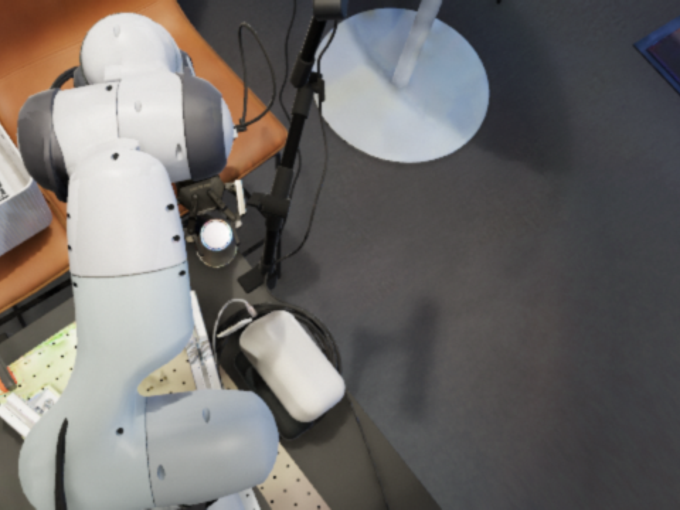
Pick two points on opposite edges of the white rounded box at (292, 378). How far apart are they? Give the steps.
Real size ≈ 17.2 cm
Edge pixels: (254, 321), (318, 417)
Size in the image = sqrt((318 - 254)^2 + (417 - 321)^2) = 115 px
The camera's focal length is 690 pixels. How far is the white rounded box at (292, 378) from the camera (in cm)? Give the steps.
Distance from the camera = focal length * real size / size in the image = 690 * 17.2 / 115 = 103.2 cm
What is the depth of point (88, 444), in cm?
63.6
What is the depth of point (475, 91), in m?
2.276
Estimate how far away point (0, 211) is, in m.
1.081
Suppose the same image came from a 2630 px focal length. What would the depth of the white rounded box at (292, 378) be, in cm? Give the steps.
Distance from the camera = focal length * real size / size in the image = 2630 * 17.2 / 115 = 393.4 cm
